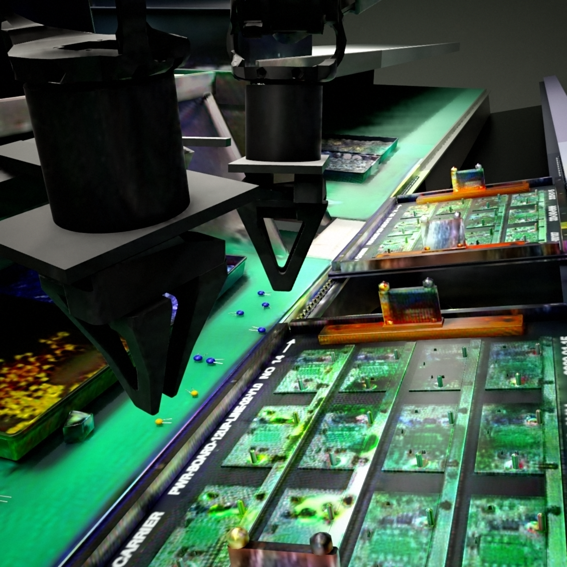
Quick check: how far is the green circuit boards near (522, 429) from the board rack near (470, 223)?
A. 23 cm
B. 46 cm
Answer:
B. 46 cm
From where this photo was taken, how far away is pixel (226, 2)?
A. 338 cm
B. 41 cm
C. 168 cm
D. 83 cm
Answer:
D. 83 cm
In this image, which is closer: the board rack near (470, 223) or the green circuit boards near (522, 429)?
A. the board rack
B. the green circuit boards
Answer:
B. the green circuit boards
Camera distance of pixel (305, 207)?
A. 88 cm
B. 49 cm
Answer:
B. 49 cm
Estimate the extra distance from the camera to pixel (110, 340) compared with pixel (229, 535).
A. 5 cm
B. 10 cm
C. 3 cm
D. 7 cm
Answer:
D. 7 cm
Is pixel (354, 200) or pixel (289, 356) the nearer one?
A. pixel (289, 356)
B. pixel (354, 200)
Answer:
A. pixel (289, 356)
How far off is pixel (478, 439) from whoever took this picture?
A. 7 cm
B. 16 cm
C. 75 cm
D. 34 cm
Answer:
D. 34 cm
